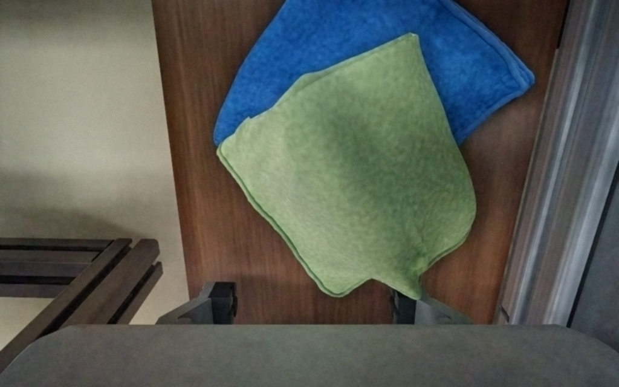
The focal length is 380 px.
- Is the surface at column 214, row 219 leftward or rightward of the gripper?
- left
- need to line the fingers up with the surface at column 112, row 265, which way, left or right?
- left
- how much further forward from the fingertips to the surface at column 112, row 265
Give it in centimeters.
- about 12.0 centimeters
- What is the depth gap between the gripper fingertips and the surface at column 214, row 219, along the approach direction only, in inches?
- about 0.4 inches
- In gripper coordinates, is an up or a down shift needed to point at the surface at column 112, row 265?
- down
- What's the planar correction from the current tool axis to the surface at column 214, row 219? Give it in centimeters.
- left: 5.1 centimeters and up: 3.5 centimeters
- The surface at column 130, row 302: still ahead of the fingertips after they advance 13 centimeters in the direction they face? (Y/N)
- N
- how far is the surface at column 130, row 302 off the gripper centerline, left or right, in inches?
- left: 5.7 inches
